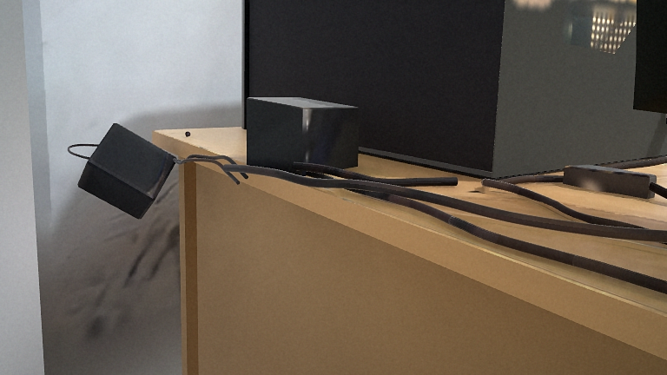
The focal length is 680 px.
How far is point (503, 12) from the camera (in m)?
0.511
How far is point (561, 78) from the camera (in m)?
0.567
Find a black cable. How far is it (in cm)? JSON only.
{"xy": [505, 184], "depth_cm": 49.0}
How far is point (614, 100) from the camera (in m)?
0.621
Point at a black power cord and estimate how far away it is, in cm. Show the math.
Location: (601, 179)
Edge pixels: (613, 193), (617, 168)
Size in the image = sqrt((617 - 613)^2 + (193 - 168)^2) = 25 px
Actual size: about 2.0 cm
Depth = focal length * actual size / size in the image = 680 * 2.0 / 25 = 54.4 cm
